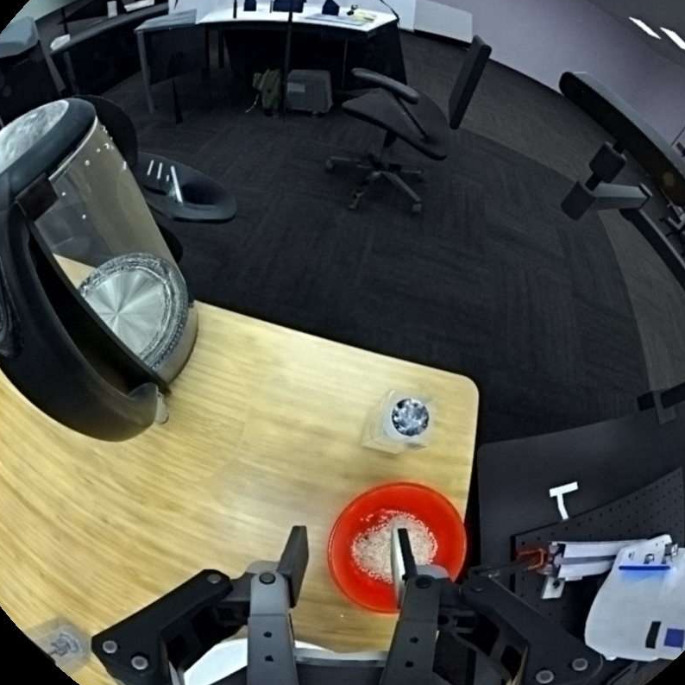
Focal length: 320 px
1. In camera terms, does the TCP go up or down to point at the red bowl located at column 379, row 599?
Down.
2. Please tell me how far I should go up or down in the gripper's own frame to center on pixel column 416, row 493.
Down: 2.9 centimetres.
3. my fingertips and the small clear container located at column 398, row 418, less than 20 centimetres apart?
Yes.
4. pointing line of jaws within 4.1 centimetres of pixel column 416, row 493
No.
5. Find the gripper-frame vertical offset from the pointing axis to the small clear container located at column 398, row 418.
Up: 4.3 centimetres.
